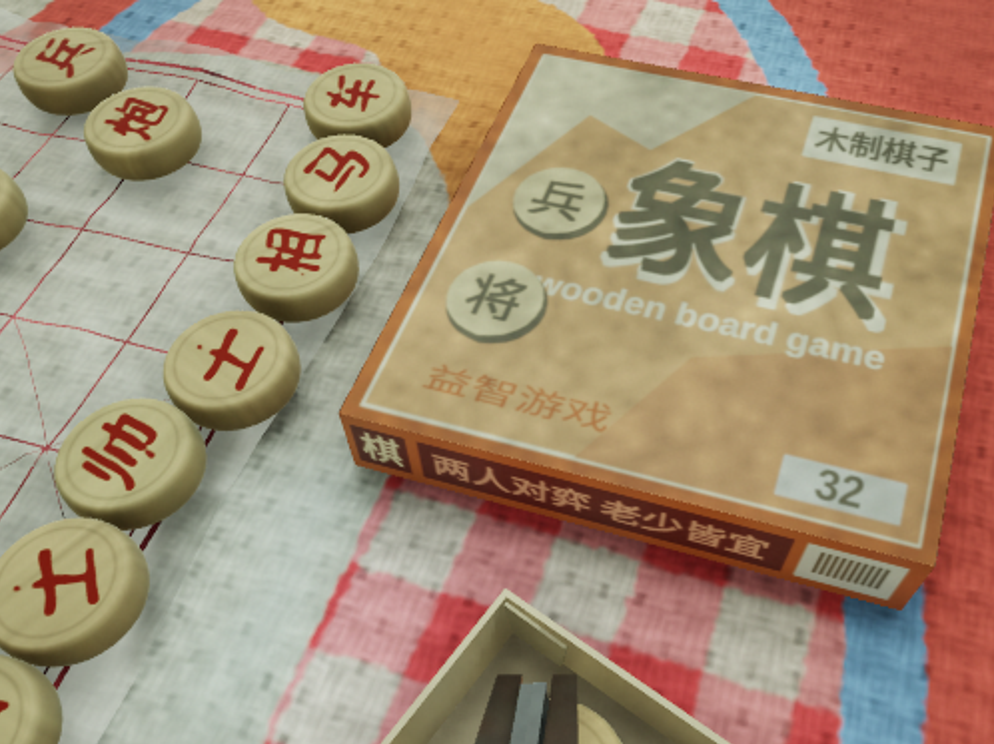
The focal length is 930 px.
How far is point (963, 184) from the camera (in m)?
0.225
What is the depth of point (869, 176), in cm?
22.7
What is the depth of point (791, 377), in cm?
19.5
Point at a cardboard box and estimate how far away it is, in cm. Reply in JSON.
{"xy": [749, 401], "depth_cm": 19.1}
